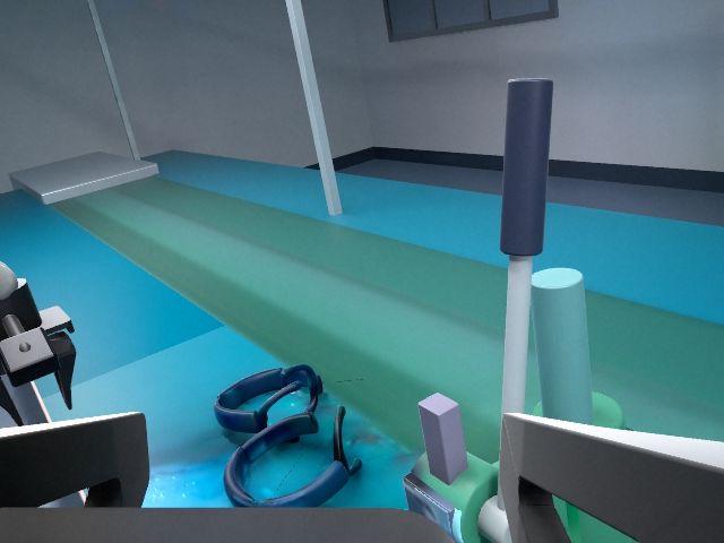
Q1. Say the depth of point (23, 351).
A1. 59cm.

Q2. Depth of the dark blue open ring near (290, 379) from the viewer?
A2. 103cm.

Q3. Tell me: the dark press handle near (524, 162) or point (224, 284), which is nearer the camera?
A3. The dark press handle near (524, 162).

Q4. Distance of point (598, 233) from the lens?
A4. 143cm.

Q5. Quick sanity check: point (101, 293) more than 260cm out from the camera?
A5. Nope.

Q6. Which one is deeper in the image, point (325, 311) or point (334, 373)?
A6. Point (325, 311).

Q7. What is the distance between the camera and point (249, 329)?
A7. 130cm.

